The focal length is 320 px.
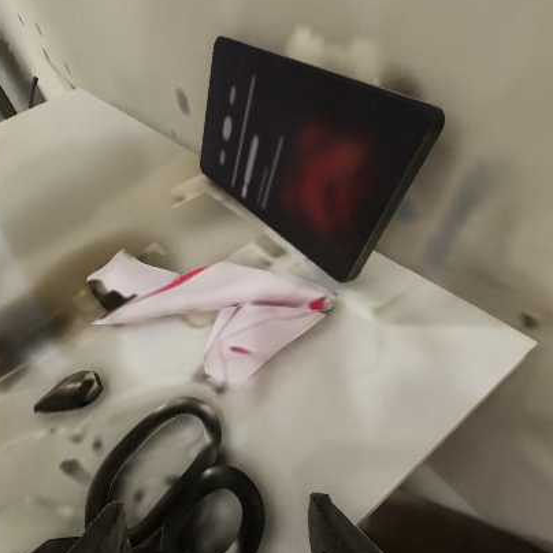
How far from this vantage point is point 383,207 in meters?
0.161

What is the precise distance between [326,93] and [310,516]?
0.587 feet

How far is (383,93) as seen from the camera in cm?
15.7

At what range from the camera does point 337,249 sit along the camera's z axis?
0.597 feet

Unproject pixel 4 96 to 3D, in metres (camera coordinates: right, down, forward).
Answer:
(-0.869, -0.546, 0.995)

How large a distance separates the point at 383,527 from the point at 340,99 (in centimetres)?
39.8

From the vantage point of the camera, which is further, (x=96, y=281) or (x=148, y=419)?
(x=96, y=281)

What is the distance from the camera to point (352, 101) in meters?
0.168

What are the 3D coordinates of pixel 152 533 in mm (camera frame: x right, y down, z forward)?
(-47, 97, 95)

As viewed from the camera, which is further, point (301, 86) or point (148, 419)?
point (301, 86)

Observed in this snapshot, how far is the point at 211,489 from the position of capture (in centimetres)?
10.7

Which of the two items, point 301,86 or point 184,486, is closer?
point 184,486

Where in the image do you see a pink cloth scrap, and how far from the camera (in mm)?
(263, 330), 162 mm

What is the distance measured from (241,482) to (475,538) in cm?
27.4

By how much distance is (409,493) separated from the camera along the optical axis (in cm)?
35.1

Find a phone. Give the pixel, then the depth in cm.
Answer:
(299,122), 19.1 cm

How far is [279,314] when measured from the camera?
16.8 centimetres

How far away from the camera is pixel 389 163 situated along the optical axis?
0.158 meters
